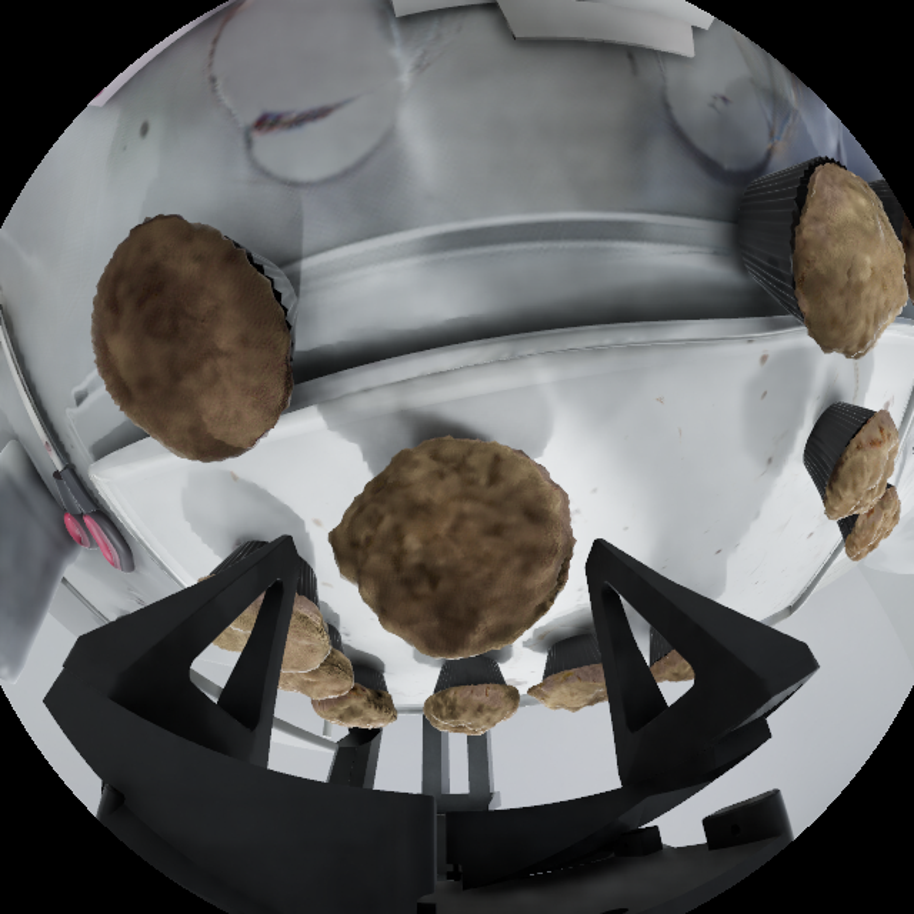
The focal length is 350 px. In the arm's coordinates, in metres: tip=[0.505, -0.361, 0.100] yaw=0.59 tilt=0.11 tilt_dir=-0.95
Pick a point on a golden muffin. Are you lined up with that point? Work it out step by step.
Golden muffin: at (766, 222)
Where the gripper would land: (443, 475)
Offset right in the picture ~ 0.101 m
Offset up in the picture ~ 0.117 m
Picture right, in the arm's axes = (cos(yaw), sin(yaw)) = (cos(0.59), sin(0.59)) = (0.831, 0.556)
Picture up, in the arm's axes = (-sin(yaw), cos(yaw)) = (-0.556, 0.831)
Move = offset right * picture right + offset up * picture up = 0.101 * (0.831, 0.556) + 0.117 * (-0.556, 0.831) = (0.019, 0.153) m
New position = tip + move = (0.505, -0.361) + (0.019, 0.153) = (0.524, -0.208) m
Distance to move = sqrt(0.019**2 + 0.153**2) = 0.154 m
Lined up (within 0.02 m)? 0.154 >= 0.02, so no
